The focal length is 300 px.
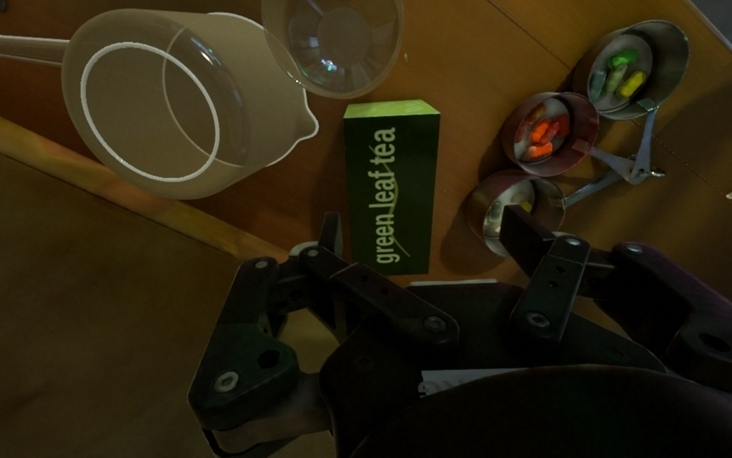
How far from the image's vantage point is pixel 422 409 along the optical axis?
4.4cm

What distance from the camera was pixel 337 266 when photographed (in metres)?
0.106

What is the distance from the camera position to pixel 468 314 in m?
0.087

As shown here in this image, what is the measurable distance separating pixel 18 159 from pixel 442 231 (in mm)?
400

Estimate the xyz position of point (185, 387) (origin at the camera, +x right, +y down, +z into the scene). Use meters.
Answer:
(-0.121, 0.106, 0.203)

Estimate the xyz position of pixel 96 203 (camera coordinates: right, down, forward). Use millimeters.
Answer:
(-241, -23, 270)

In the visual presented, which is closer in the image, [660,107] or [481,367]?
[481,367]

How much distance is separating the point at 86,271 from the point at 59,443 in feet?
0.378

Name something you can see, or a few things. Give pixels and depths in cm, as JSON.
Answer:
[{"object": "clear container", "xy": [180, 115], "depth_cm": 16.9}, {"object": "yellow rod", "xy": [622, 94], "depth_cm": 26.5}, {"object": "green rod", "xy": [612, 60], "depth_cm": 25.5}]

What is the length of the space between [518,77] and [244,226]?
312mm

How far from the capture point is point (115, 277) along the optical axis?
0.760 feet

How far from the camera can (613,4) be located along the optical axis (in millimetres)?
246

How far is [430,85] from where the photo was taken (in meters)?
0.273

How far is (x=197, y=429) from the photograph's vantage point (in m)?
0.190

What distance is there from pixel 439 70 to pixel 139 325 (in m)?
0.312

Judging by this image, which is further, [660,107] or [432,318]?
[660,107]

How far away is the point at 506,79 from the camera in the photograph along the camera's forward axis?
27.1cm

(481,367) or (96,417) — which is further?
(96,417)
